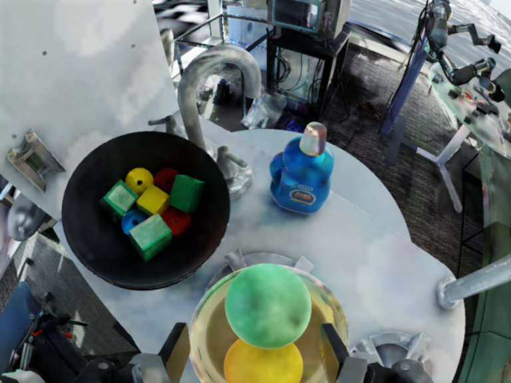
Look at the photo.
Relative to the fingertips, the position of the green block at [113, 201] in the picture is higher.
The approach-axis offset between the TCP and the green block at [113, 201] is 0.114m.
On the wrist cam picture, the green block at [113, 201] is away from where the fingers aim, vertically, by 0.063m up.
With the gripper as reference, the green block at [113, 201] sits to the left.
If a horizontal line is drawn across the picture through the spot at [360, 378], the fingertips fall above it.
